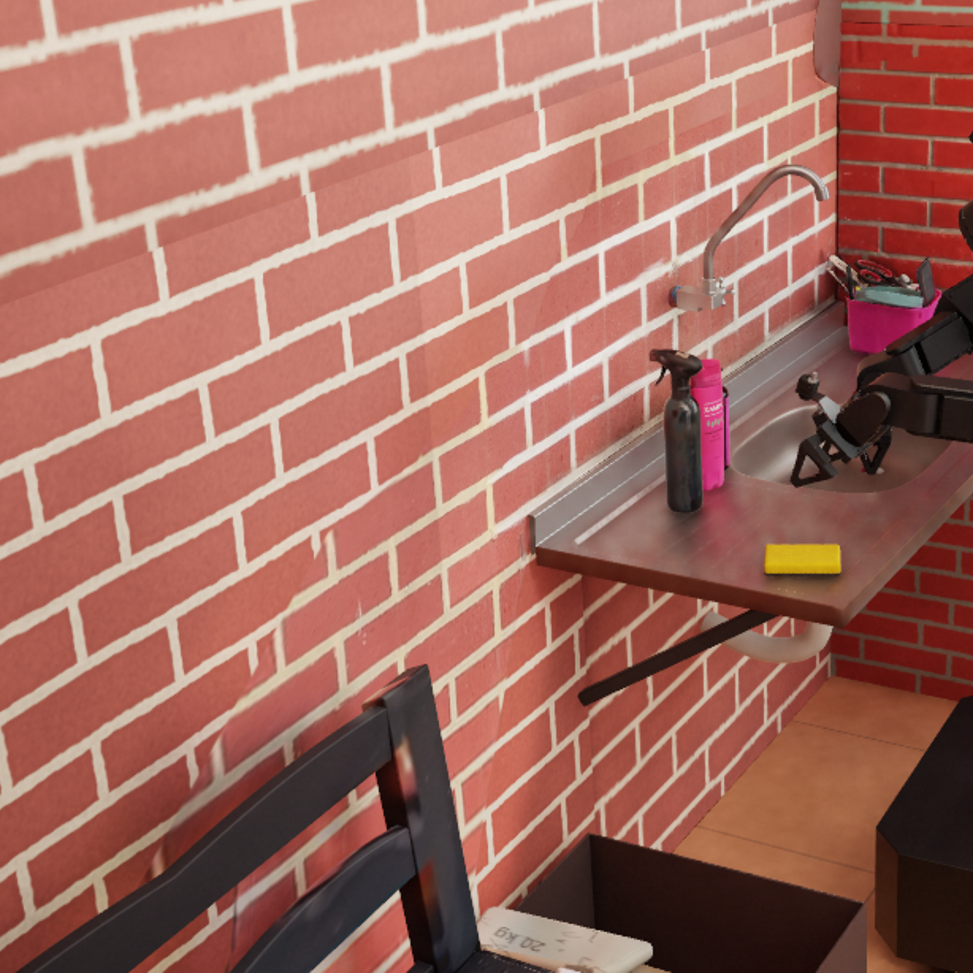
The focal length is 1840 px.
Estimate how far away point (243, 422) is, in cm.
220.1
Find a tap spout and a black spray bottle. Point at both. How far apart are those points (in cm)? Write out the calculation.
Tap spout: pixel (720, 235), depth ≈ 305.9 cm
Black spray bottle: pixel (680, 433), depth ≈ 288.8 cm
Difference across the image ≈ 33.9 cm
Depth difference = 305.9 − 288.8 = 17.1 cm
Total distance = √(difference across the image² + depth difference²) = √(33.9² + 17.1²) = 38.0 cm
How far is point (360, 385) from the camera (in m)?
2.40
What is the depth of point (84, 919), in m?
2.09
